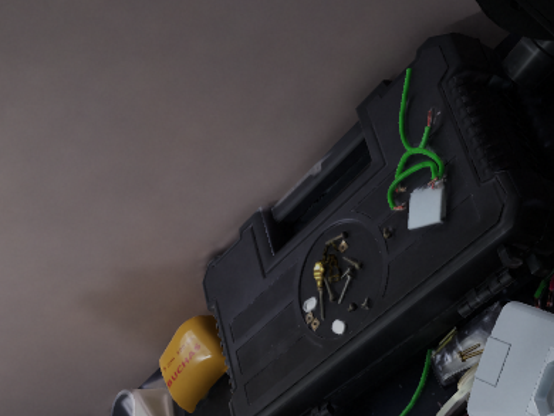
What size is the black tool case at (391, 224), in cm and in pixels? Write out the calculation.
Real span ~ 29.3 cm
Endpoints: (223, 346), (524, 130)
Apparent span = sqrt((524 - 223)**2 + (346 - 130)**2) = 370 px
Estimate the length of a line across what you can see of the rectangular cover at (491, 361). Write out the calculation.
Real span ~ 2.7 cm
Endpoints: (485, 381), (499, 340)
Apparent span = sqrt((499 - 485)**2 + (381 - 340)**2) = 43 px
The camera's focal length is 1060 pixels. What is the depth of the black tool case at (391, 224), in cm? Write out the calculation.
Depth = focal length * real span / apparent span = 1060 * 29.3 / 370 = 83.9 cm
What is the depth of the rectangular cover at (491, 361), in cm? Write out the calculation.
Depth = focal length * real span / apparent span = 1060 * 2.7 / 43 = 66.6 cm
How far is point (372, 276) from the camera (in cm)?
74.7
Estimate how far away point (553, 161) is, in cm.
70.1
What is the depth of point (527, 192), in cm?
65.1
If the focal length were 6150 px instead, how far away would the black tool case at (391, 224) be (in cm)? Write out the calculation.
Depth = focal length * real span / apparent span = 6150 * 29.3 / 370 = 487.0 cm
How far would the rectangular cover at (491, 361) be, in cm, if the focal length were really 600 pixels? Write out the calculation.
Depth = focal length * real span / apparent span = 600 * 2.7 / 43 = 37.7 cm
